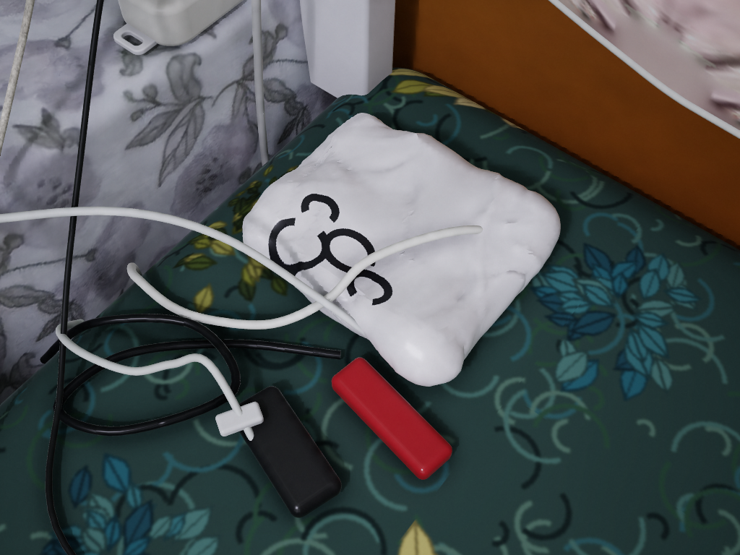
What is the true 3D distance from the red block at (405, 427) to pixel (237, 161)?
A: 16.2 cm B: 24.1 cm
=> B
Is the red block at (405, 427) out past 20 cm from the camera?
A: No B: Yes
=> B
So how far away from us is the power bank at (274, 436) in this picture?
A: 74.0 cm B: 43.1 cm
=> B
